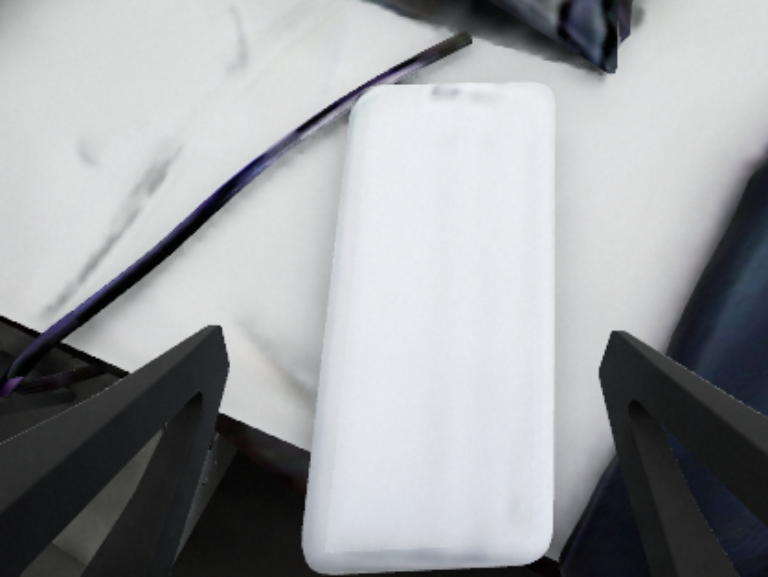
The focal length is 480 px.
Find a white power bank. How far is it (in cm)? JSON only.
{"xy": [394, 475], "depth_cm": 13.6}
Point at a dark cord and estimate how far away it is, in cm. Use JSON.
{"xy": [193, 219], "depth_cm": 17.2}
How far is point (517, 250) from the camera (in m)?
0.15
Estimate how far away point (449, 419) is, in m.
0.14
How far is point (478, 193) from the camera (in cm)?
15.6
